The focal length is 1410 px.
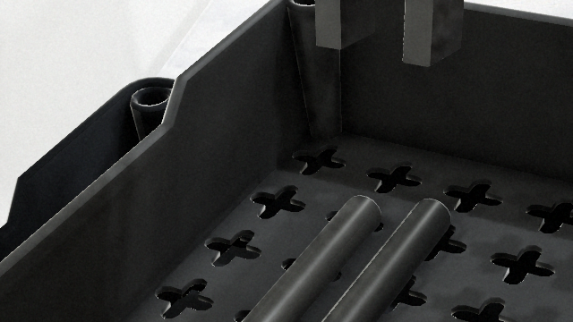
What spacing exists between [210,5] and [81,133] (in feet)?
1.15

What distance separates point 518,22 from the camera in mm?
420

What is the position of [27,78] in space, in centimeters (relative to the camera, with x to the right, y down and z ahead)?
(-12.0, -3.8, 65.2)

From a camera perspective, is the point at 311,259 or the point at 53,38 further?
the point at 53,38

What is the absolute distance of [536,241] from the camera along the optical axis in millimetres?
412

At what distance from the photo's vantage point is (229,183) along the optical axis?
1.437 ft

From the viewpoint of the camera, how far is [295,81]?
1.514ft

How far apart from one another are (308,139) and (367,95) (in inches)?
1.04

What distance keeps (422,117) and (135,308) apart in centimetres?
11.5

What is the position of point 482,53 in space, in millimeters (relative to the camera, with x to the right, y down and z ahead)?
(60, -33, 431)

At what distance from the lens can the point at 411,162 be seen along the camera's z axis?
0.46 m

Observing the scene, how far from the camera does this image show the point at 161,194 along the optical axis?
40.8cm

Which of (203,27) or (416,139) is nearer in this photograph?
(416,139)

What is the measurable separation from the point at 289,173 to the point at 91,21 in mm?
286

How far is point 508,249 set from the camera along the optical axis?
0.41 meters

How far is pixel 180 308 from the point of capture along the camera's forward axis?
0.49m

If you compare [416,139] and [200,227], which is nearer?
[200,227]

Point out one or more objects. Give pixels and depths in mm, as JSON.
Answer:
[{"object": "black rod", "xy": [393, 266], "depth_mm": 398}]
